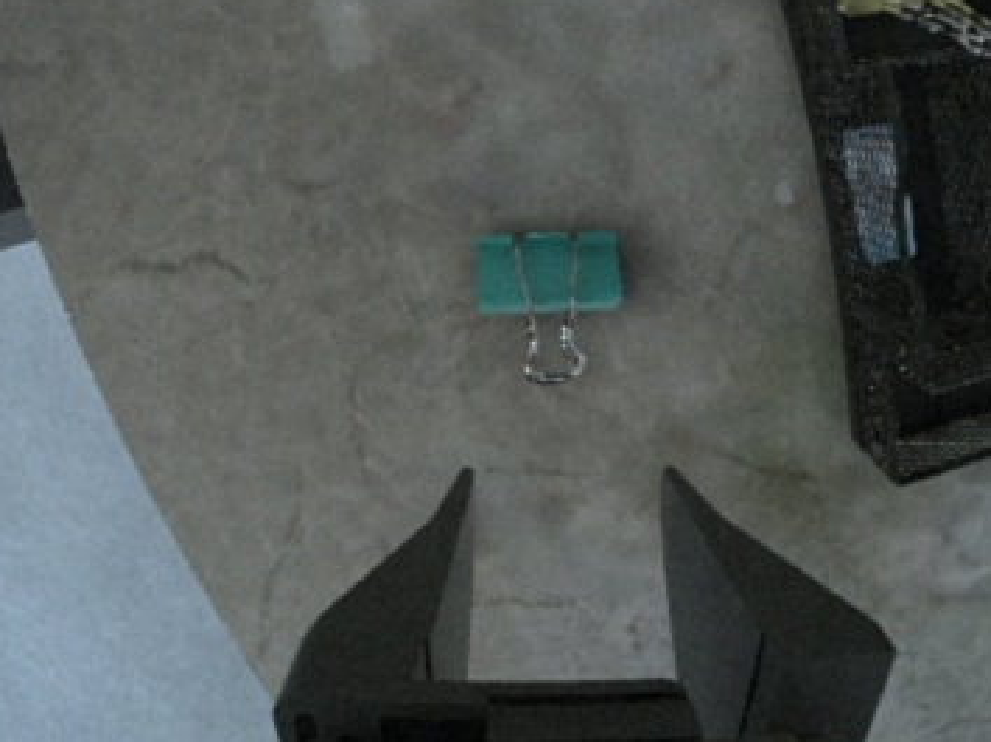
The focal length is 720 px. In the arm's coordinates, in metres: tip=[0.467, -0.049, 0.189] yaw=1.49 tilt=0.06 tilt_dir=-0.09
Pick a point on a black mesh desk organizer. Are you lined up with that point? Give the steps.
Black mesh desk organizer: at (950, 309)
Spot straight below the gripper: (550, 358)
Gap right in the picture ≈ 0.162 m
Gap up in the picture ≈ 0.026 m
Picture right, in the arm's axes = (cos(yaw), sin(yaw)) = (cos(1.49), sin(1.49)) = (0.081, 0.997)
Picture up, in the arm's axes = (-sin(yaw), cos(yaw)) = (-0.997, 0.081)
Move = gap right × picture right + gap up × picture up = 0.162 × (0.081, 0.997) + 0.026 × (-0.997, 0.081) = (-0.013, 0.164) m
New position = tip + move = (0.467, -0.049) + (-0.013, 0.164) = (0.454, 0.115) m
Distance to move = √((-0.013)² + 0.164²) = 0.165 m
Lined up (within 0.02 m)? 0.165 ≥ 0.02, so no
